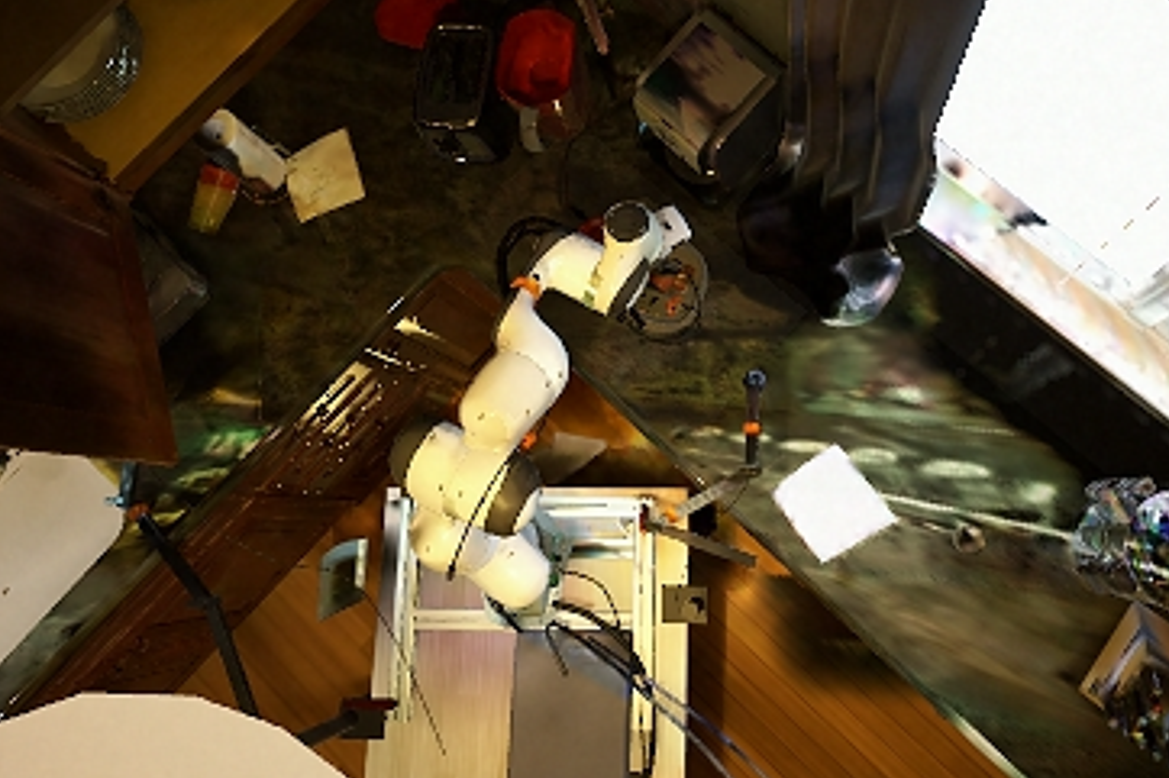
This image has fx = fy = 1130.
Measure the width of the white paper near (831, 498) from the image. Answer in feet.
0.5 feet
How far back from the lens is the white paper near (831, 498) (feet)?
6.8 feet
